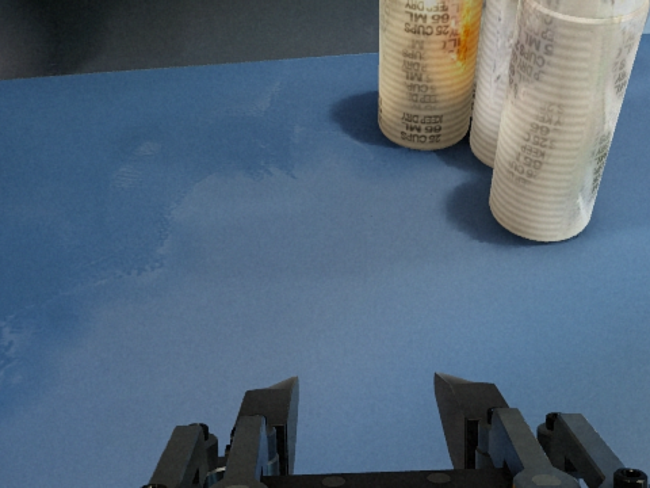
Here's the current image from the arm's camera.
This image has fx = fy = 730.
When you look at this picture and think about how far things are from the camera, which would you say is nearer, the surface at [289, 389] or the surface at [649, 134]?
the surface at [289, 389]
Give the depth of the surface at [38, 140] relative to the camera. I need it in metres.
roughly 0.459 metres
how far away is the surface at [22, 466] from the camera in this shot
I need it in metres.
roughly 0.300 metres
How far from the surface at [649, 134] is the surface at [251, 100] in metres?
roughly 0.254 metres
